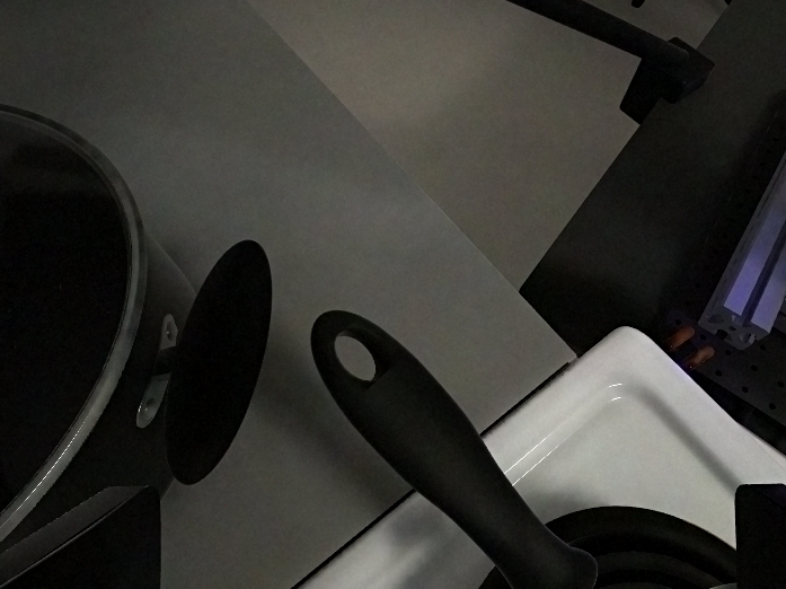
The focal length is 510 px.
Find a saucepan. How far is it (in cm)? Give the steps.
Location: (408, 395)
Opposite edges: (414, 489), (477, 432)
Size in pixels = sqrt((477 - 414)^2 + (489 - 432)^2) = 85 px
Physical size: about 3.0 cm
Distance from the camera = focal length * physical size / size in pixels = 510 * 3.0 / 85 = 18.0 cm
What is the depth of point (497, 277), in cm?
33.0
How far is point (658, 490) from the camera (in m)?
0.273
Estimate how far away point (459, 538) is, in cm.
25.8
